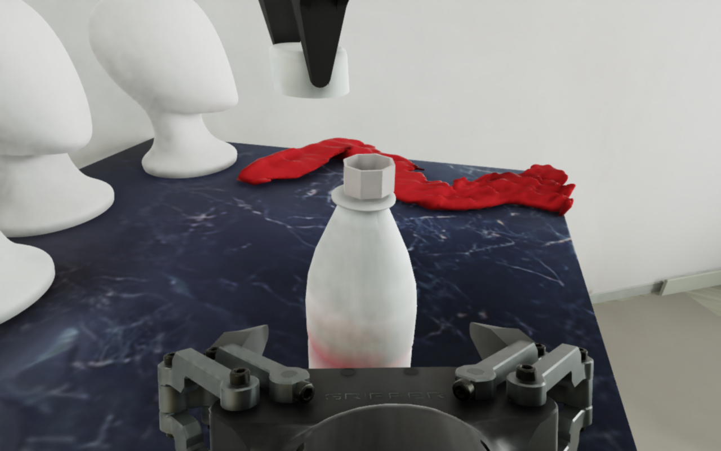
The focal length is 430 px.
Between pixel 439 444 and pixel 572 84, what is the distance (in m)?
1.27

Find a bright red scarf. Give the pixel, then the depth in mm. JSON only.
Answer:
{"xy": [533, 188], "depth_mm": 633}

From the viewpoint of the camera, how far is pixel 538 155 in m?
1.22

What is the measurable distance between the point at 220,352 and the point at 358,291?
0.09 metres

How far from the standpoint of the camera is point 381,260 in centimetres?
21.6

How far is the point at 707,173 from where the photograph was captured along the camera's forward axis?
4.712 feet

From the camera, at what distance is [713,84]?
1.26 m

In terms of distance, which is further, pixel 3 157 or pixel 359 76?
pixel 359 76

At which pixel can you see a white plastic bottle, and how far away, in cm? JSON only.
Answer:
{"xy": [366, 250], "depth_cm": 21.4}

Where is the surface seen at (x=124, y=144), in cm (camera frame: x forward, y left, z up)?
(92.4, 50.6, 17.5)

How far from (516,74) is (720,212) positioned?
106.6 centimetres

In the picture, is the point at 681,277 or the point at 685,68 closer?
the point at 685,68

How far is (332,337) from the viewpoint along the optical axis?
23.0 cm

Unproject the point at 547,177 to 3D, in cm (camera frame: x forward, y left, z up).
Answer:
(66.4, -28.8, 7.4)

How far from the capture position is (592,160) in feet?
4.20

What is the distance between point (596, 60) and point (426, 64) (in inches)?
18.76

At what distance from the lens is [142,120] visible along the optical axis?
2.992 feet

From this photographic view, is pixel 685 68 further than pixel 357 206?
Yes

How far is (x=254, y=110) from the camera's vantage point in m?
0.96
